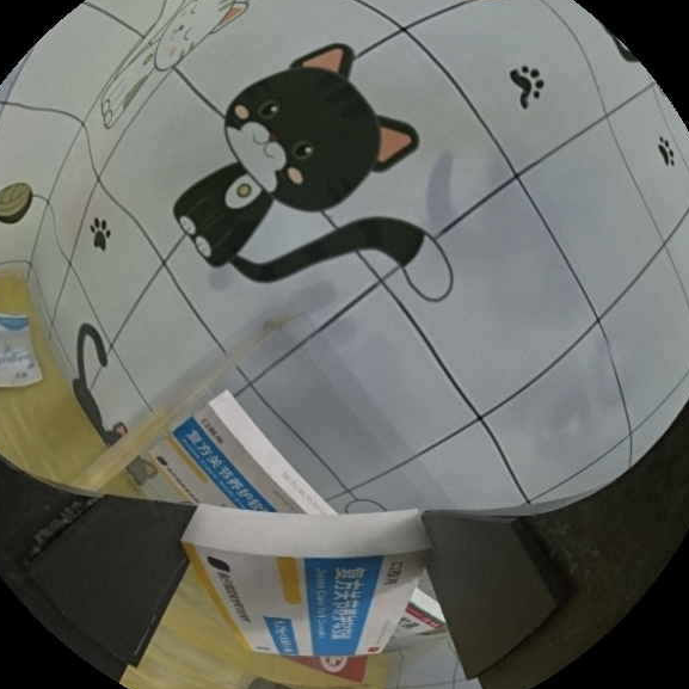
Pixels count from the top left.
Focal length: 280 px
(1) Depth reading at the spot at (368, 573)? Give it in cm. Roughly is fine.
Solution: 7
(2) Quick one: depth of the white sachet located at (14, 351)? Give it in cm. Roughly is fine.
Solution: 18
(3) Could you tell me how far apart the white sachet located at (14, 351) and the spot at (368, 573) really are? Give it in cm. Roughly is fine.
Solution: 43
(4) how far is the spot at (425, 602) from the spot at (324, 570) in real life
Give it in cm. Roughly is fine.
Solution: 19
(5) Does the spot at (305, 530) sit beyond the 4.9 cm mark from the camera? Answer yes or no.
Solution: Yes.
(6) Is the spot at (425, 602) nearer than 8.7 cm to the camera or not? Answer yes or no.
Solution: No.
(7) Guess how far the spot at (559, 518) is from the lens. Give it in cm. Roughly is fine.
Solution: 3
